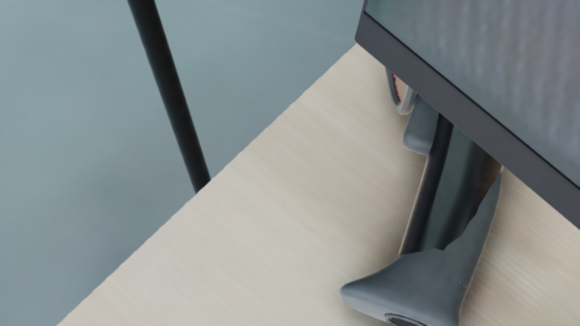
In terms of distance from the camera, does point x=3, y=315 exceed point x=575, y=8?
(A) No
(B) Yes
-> (B) Yes
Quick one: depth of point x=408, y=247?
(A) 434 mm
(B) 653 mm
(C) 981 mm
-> (A) 434 mm
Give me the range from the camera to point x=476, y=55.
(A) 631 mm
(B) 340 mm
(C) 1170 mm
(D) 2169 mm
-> (B) 340 mm
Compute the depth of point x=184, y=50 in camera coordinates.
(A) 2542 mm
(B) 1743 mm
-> (B) 1743 mm
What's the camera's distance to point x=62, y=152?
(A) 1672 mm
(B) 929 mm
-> (A) 1672 mm
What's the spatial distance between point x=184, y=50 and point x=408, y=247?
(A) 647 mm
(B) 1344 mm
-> (B) 1344 mm
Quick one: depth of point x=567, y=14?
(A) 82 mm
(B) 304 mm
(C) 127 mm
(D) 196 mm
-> (B) 304 mm
